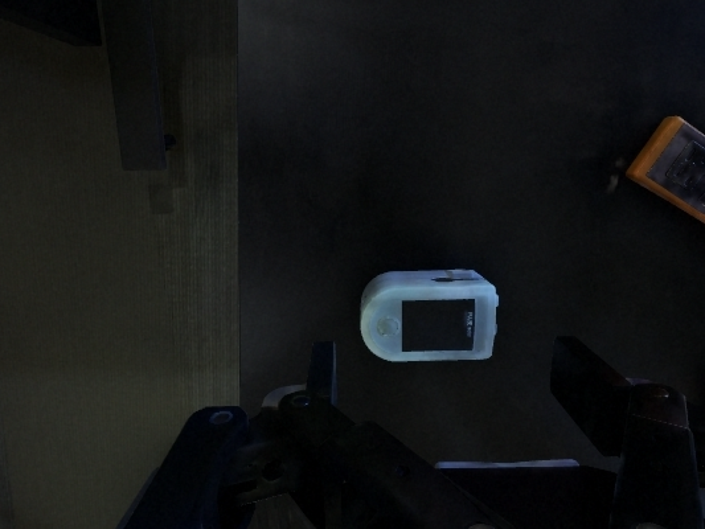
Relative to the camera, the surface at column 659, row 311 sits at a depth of 23.5 centimetres.
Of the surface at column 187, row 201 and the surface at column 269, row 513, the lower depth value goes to the surface at column 269, row 513.
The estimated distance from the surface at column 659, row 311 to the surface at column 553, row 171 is 9.5 centimetres.
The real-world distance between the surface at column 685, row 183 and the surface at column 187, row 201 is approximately 89.1 centimetres.
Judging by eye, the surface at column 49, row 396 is 105.0 centimetres from the camera.
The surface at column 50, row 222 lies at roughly 95.4 centimetres from the camera.
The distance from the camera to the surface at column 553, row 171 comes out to 21.8 centimetres.
